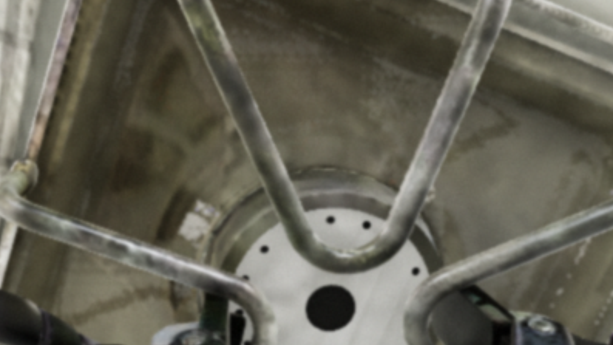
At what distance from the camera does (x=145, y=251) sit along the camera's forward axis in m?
0.131

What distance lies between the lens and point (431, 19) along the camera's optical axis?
6.81 inches

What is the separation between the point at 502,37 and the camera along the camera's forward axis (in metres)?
0.178

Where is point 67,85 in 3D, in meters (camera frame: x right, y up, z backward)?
(-0.079, 0.029, -0.157)

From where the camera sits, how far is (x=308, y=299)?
0.177m

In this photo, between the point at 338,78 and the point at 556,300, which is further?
the point at 556,300

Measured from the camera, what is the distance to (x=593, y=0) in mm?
173

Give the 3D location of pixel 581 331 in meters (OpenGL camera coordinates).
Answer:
(0.105, -0.062, -0.208)

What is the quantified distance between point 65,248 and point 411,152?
0.461ft

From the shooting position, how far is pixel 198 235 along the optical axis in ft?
0.612

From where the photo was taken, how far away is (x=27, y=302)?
11.7cm

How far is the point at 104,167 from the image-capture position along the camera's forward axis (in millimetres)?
184

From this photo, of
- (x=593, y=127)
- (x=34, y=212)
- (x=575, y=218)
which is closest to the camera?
(x=34, y=212)

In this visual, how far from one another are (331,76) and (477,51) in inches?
2.73

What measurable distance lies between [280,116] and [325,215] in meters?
0.043

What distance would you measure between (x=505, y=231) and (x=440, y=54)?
0.078 m

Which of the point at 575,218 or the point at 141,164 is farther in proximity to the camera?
the point at 141,164

